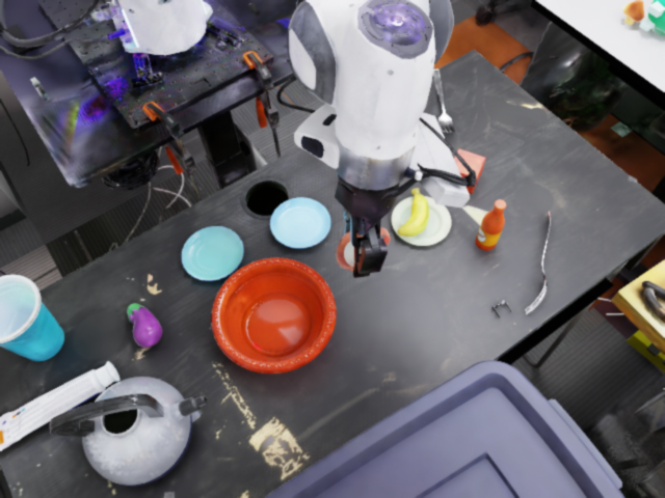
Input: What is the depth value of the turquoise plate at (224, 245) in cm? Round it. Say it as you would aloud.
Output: Ninety-four centimetres
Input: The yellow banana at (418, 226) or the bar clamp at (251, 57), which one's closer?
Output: The yellow banana
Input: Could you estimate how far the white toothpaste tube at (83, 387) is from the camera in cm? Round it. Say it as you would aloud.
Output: Eighty centimetres
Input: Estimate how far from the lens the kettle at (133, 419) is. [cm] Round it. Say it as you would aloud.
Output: Eighty centimetres
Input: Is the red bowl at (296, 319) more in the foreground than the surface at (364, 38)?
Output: No
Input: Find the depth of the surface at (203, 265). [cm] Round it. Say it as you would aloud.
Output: Ninety-two centimetres
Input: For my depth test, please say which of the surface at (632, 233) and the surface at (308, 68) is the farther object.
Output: The surface at (632, 233)
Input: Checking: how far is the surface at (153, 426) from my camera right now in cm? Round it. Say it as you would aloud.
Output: Seventy-two centimetres
